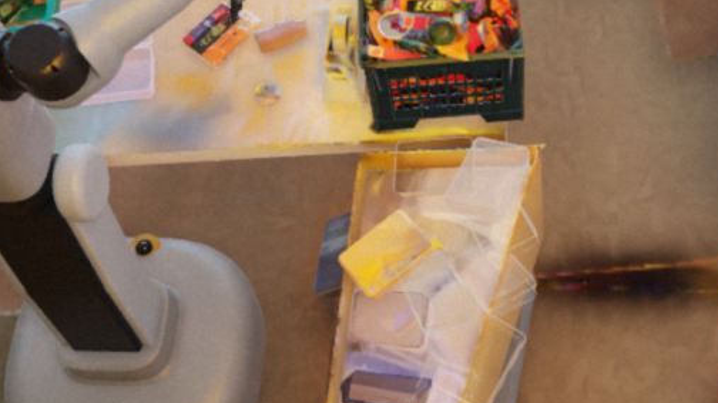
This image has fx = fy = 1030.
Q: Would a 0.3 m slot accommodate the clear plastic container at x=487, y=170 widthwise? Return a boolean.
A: True
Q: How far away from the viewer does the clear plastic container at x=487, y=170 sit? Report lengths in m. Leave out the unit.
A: 1.92
